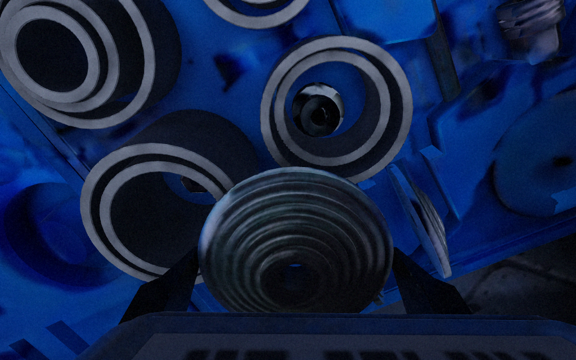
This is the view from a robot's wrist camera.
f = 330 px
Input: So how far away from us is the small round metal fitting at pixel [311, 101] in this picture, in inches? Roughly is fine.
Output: 8 in
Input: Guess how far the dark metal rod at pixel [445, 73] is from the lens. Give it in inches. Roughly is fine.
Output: 8 in
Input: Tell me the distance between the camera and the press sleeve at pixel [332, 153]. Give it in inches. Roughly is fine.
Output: 8 in
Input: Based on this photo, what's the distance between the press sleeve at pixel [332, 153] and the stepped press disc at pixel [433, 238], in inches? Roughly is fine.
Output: 3 in
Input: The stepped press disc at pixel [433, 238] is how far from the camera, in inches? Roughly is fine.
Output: 8 in
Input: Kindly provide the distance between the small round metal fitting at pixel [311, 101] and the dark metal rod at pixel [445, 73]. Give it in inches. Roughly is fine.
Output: 3 in
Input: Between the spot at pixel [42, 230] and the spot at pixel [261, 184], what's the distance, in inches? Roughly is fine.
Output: 9 in
